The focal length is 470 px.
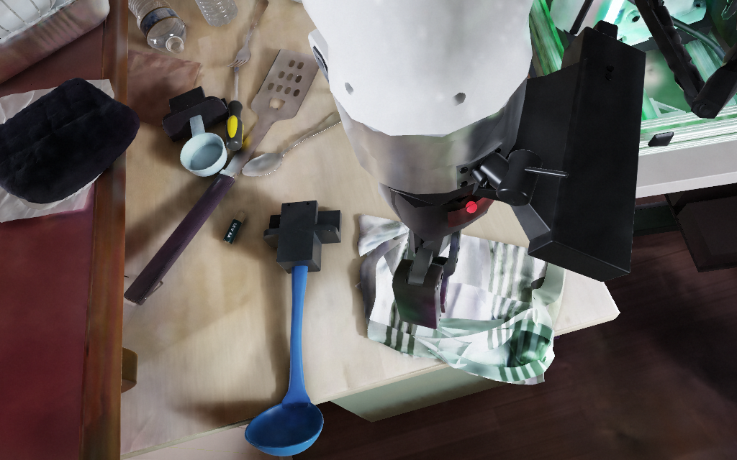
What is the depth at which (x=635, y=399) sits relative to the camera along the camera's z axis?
1.31m

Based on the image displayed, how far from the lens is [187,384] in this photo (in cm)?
59.4

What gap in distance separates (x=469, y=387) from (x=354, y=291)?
70.2 centimetres

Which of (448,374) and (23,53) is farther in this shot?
(448,374)

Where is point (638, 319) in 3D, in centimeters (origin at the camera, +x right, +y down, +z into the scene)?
(79.9, 26.5, 139.9)

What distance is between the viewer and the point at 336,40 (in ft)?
0.53

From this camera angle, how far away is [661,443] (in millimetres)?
1252

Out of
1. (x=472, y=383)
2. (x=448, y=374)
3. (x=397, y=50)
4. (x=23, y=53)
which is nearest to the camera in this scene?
(x=397, y=50)

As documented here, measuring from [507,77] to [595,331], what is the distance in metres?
1.42

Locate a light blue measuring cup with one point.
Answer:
(200,153)

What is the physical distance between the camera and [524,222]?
22.4 cm

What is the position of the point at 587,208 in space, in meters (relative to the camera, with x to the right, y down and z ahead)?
(0.098, -0.010, 0.212)

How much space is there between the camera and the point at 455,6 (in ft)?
0.45

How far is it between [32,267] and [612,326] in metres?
1.43

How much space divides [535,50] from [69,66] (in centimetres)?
73.6

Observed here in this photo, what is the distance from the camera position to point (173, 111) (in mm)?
750

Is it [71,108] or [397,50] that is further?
[71,108]

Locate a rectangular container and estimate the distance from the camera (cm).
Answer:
(42, 37), 65.4 cm

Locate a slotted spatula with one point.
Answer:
(201, 210)

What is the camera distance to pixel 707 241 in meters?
1.24
